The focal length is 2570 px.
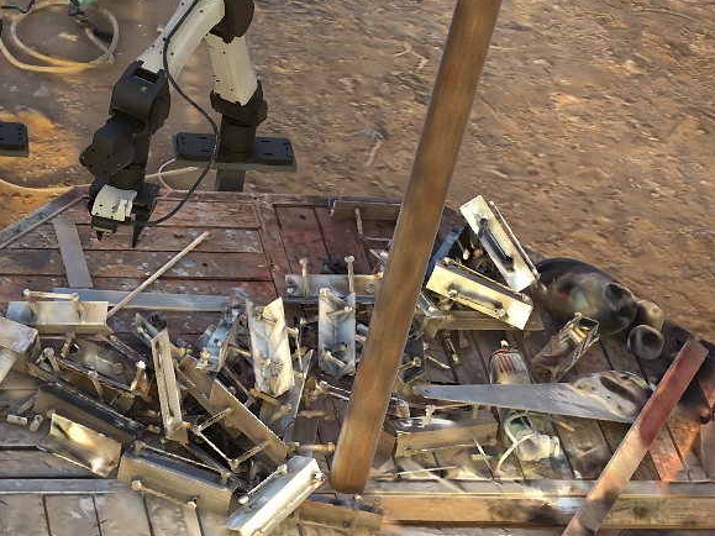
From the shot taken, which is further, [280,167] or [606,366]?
[280,167]

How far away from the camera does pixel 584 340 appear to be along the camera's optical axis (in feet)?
13.49

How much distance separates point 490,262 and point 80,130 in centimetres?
170.5

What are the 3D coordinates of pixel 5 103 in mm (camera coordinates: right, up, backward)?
(-778, 365, -5670)

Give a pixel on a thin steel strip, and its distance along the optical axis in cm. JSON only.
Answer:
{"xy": [72, 251], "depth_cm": 411.2}

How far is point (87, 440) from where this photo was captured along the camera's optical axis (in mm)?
3704

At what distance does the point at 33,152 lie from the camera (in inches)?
218.21

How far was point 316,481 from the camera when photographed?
3.64 m

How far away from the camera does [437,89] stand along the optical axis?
334.6 centimetres

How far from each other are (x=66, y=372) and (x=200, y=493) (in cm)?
32.9

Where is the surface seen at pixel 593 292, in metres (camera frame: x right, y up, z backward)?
(0.382, -0.039, -4.163)

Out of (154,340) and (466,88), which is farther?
(154,340)

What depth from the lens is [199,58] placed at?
6016mm

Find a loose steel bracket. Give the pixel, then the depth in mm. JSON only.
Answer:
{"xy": [548, 363], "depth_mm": 4030}

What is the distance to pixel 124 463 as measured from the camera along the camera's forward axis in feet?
12.01

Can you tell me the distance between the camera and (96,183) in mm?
4025

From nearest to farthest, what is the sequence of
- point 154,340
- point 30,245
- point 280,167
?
point 154,340
point 30,245
point 280,167

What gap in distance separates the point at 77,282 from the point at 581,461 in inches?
33.06

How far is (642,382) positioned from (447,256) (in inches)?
14.53
